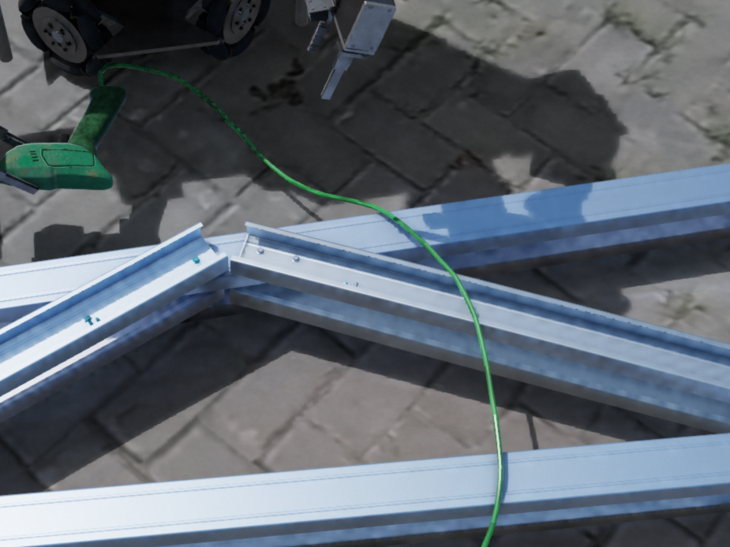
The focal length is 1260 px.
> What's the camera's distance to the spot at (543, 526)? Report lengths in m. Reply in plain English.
Somewhere near 1.69 m.
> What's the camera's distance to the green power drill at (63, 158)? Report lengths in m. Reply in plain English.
Somewhere near 1.79 m.
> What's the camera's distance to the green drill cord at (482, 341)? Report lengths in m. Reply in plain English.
Somewhere near 1.69 m.
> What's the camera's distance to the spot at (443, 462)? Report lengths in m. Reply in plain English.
Somewhere near 1.63 m.
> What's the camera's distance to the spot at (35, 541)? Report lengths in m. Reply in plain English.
Somewhere near 1.53 m.
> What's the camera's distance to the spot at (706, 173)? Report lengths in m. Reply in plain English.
Somewhere near 1.93 m.
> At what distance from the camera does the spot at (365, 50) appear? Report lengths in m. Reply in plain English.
It's 1.60 m away.
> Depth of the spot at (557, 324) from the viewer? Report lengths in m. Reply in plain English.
Around 1.75 m.
